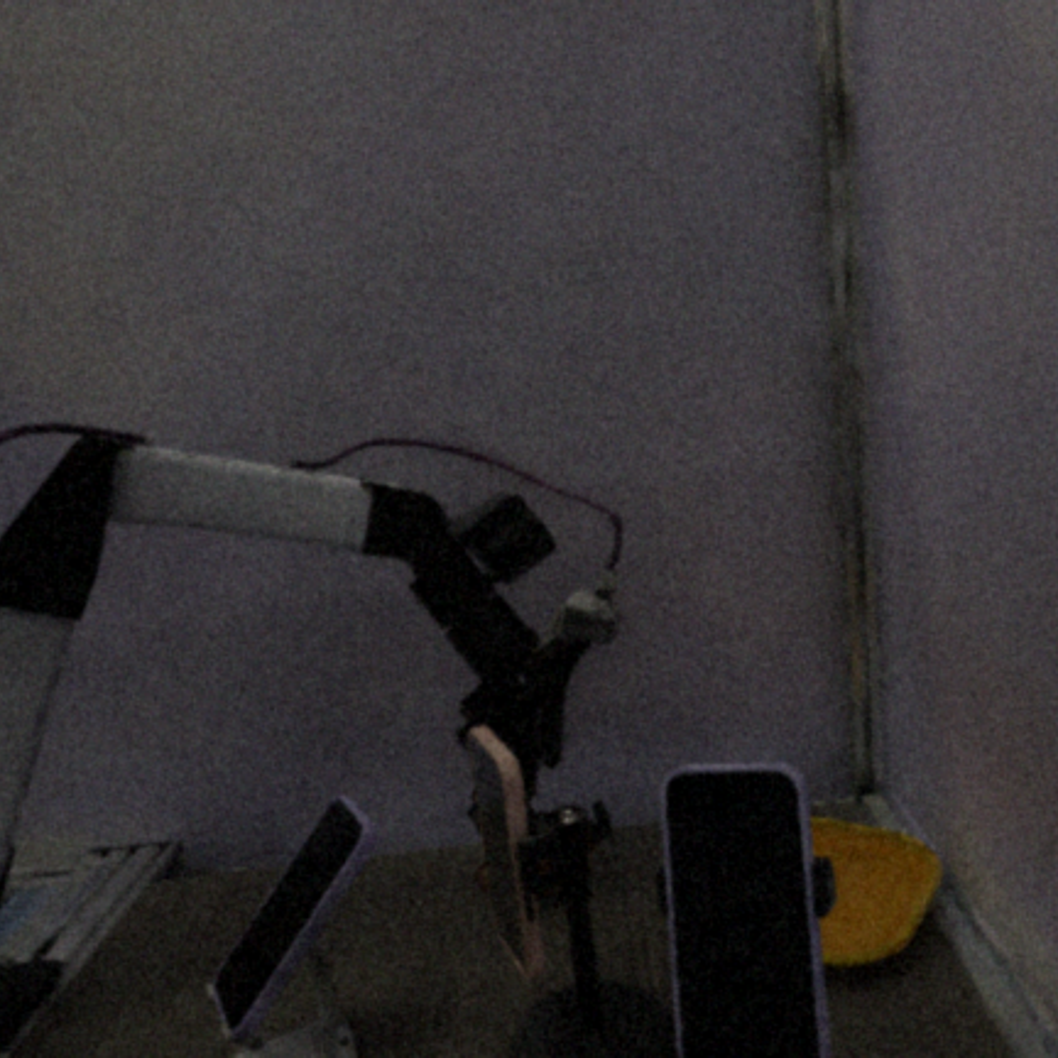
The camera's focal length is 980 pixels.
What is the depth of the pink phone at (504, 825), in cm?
63.2
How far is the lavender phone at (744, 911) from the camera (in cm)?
50.3
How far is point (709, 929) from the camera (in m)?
0.487
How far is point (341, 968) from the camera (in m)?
0.789
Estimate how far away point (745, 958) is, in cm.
47.9
